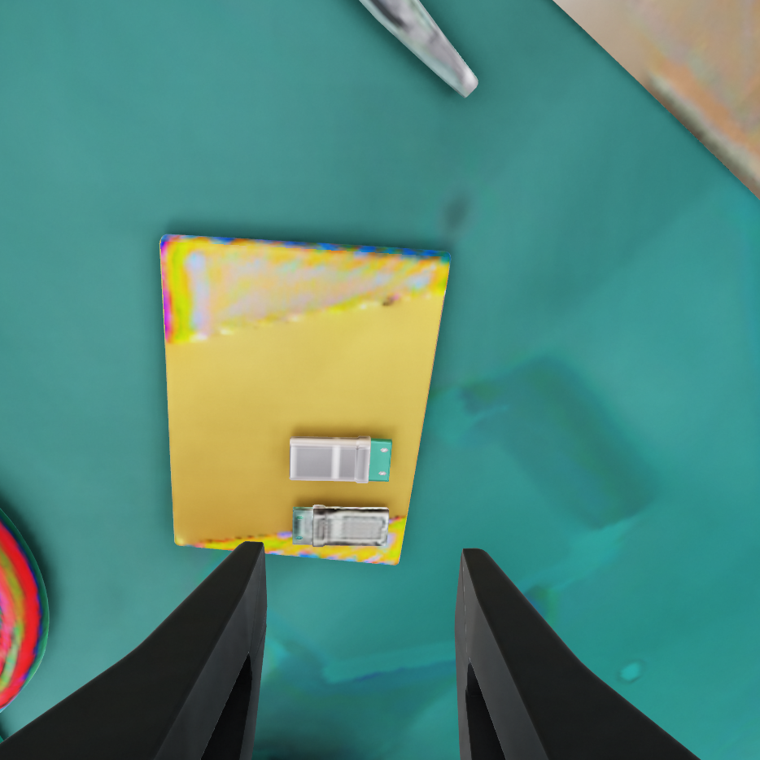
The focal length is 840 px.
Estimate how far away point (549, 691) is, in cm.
7.4
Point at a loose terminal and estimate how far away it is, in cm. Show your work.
Pixel: (321, 524)
Endpoints: (292, 525), (387, 525)
Size in the image = 387 - 292 = 95 px
Physical size ≈ 1.7 cm
Depth = focal length × physical size / size in the image = 840 × 1.7 / 95 = 15.0 cm
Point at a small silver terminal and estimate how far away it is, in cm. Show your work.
Pixel: (352, 463)
Endpoints: (289, 459), (390, 459)
Size in the image = 390 - 289 = 101 px
Physical size ≈ 1.6 cm
Depth = focal length × physical size / size in the image = 840 × 1.6 / 101 = 13.3 cm
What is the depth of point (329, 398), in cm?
13.5
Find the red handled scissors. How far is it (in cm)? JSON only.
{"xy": [8, 561], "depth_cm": 14.6}
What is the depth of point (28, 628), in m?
0.15
